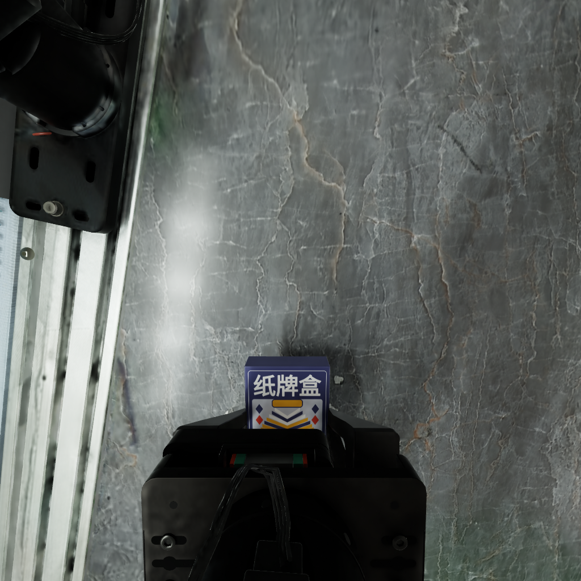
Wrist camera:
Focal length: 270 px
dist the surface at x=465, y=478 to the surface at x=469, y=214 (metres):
0.254
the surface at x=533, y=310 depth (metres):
0.240
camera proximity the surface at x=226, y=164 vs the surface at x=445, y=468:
surface at x=226, y=164
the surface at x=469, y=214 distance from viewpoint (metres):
0.228
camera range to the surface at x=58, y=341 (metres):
0.238
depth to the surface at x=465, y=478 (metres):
0.262
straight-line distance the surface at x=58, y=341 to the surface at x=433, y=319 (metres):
0.337
